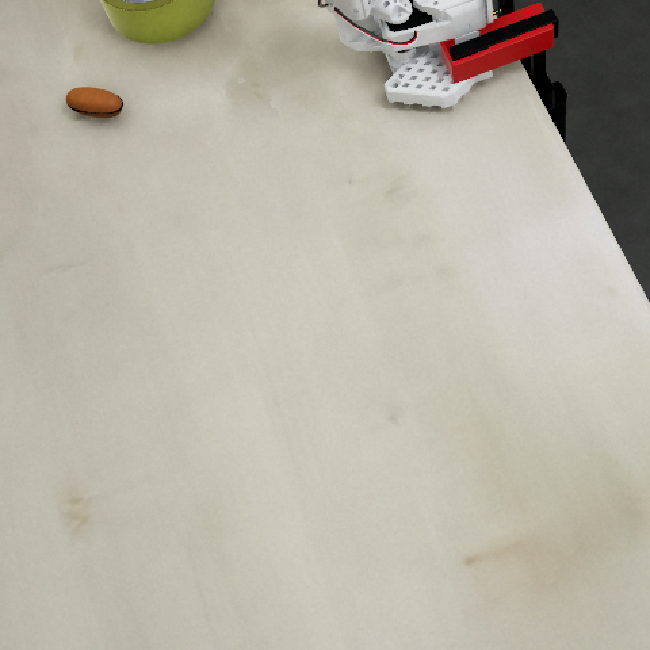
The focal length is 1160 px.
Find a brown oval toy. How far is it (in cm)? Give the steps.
Location: (104, 104)
Endpoints: (66, 102), (122, 102)
Apparent span = 122 − 66 = 56 px
Actual span ≈ 4.9 cm
Distance = focal length × actual span ÷ apparent span = 1160 × 4.9 ÷ 56 = 101.5 cm
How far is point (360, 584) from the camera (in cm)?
79.5
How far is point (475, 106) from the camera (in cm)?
95.1
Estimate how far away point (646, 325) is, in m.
0.853
